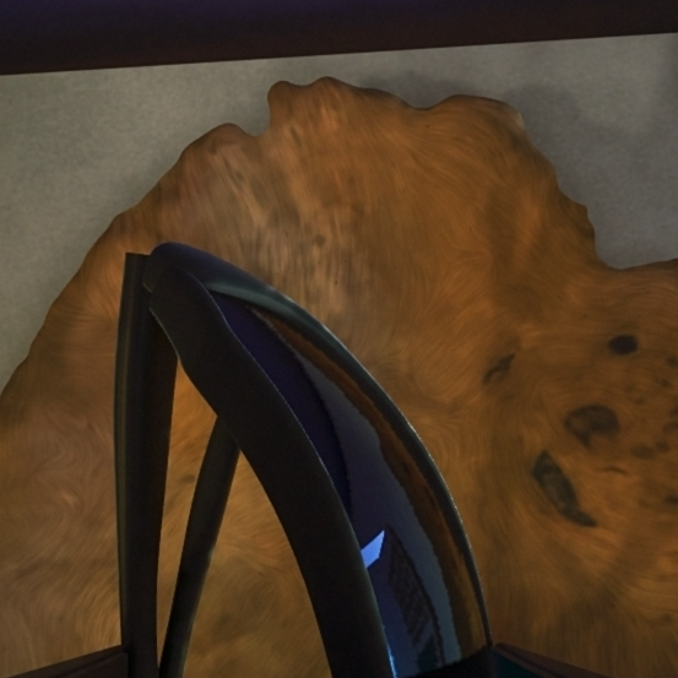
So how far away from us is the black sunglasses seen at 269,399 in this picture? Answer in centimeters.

Estimated at 7.6 centimeters.

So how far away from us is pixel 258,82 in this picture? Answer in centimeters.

Estimated at 26.4 centimeters.

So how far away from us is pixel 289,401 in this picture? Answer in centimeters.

Estimated at 7.9 centimeters.

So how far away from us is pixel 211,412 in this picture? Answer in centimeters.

Estimated at 22.0 centimeters.

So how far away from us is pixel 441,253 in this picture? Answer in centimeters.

Estimated at 22.4 centimeters.

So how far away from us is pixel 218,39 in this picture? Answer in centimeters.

Estimated at 31.0 centimeters.

